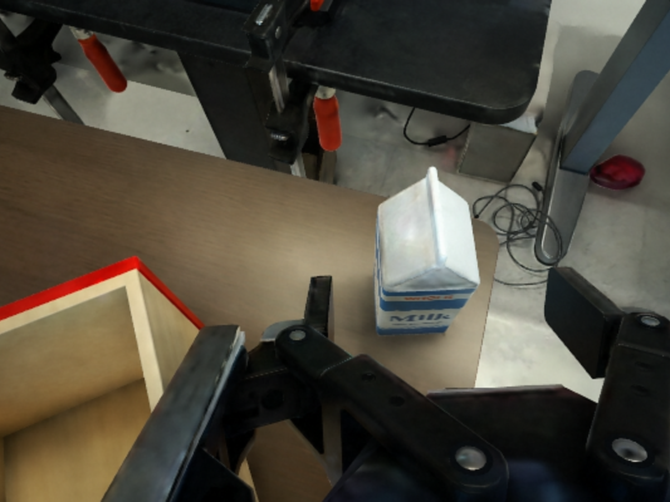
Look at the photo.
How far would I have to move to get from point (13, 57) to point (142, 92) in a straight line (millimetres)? 945
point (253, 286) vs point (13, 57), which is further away point (13, 57)
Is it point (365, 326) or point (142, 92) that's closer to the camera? point (365, 326)
